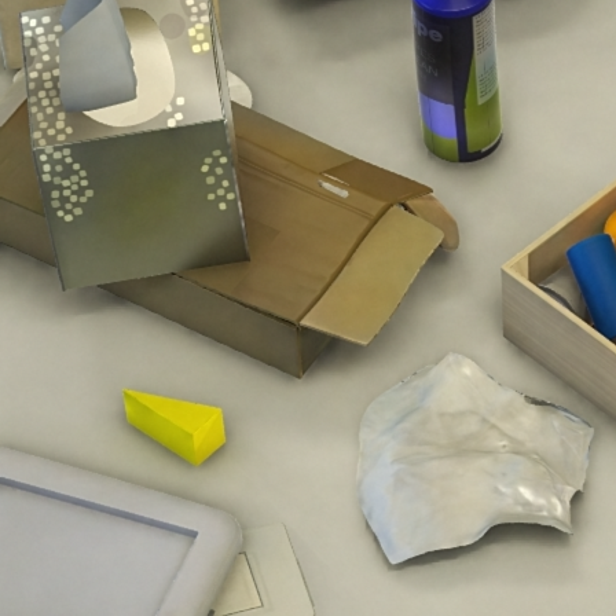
Determine whether the crumpled white sheet at pixel x=422, y=475 is wider than 0.71 ft.
a. No b. Yes
a.
